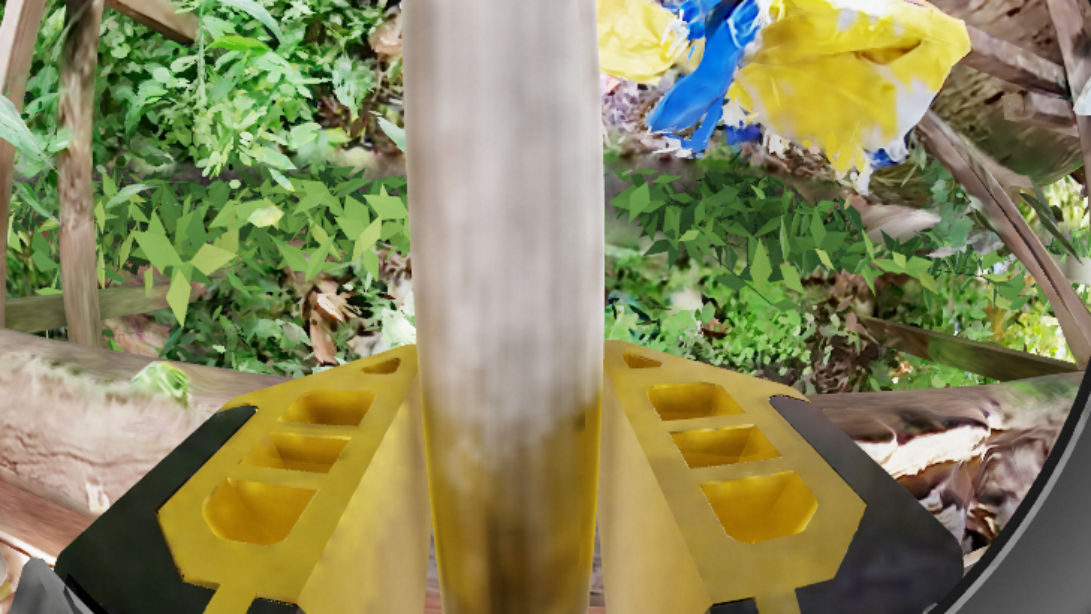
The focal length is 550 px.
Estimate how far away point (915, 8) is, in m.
0.46
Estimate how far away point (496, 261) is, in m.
0.07
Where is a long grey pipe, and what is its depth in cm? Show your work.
Pixel: (473, 306)
Edge pixels: (408, 219), (604, 212)
Span in pixels = sqrt((604 - 408)^2 + (219 - 212)^2) = 196 px
True span ≈ 2.5 cm
Depth = focal length * true span / span in pixels = 550 * 2.5 / 196 = 7.0 cm
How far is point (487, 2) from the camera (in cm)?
6.0
